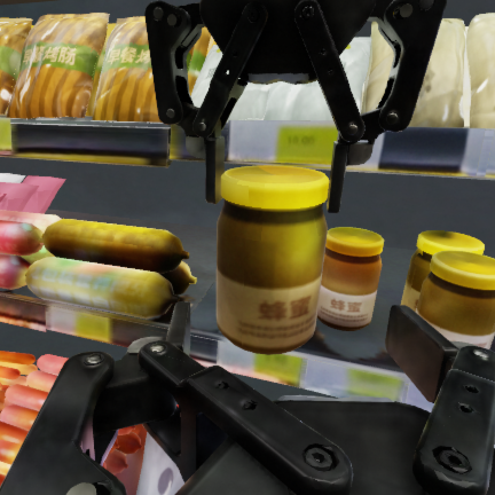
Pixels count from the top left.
How far away from the viewer does the honey jar located at <250, 232> sit (centimeters)? Answer in a sentence.
The camera is 19.9 centimeters from the honey jar located at <250, 232>.
Tell me if the honey jar located at <250, 232> would slide into a 10 centimeters opening without touching the sides. (yes/no)
Yes.
How long is the honey jar located at <250, 232> in reality (centimeters)? Tell me briefly.
11.7 centimeters, roughly.
